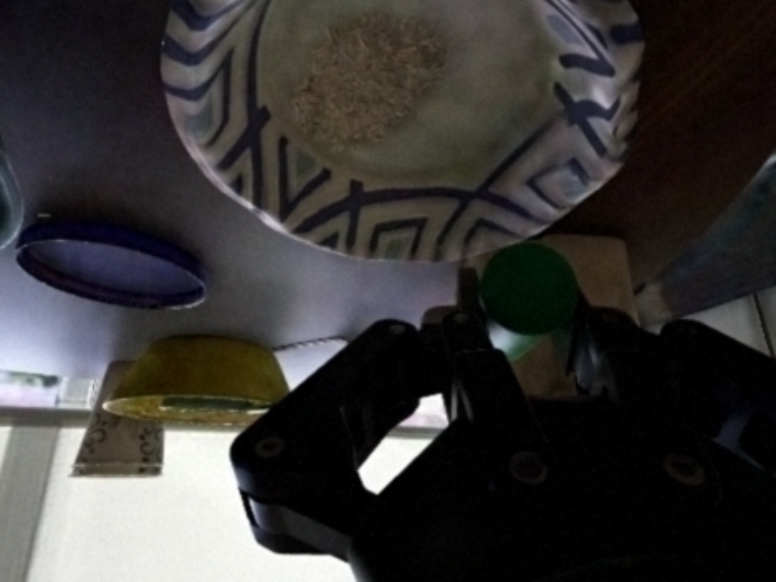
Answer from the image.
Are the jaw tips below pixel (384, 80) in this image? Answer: yes
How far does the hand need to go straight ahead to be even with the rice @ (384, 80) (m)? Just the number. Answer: 0.030
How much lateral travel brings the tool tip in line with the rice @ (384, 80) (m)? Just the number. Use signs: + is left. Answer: 0.047
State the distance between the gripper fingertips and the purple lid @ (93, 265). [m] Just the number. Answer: 0.273
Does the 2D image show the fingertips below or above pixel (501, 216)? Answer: below
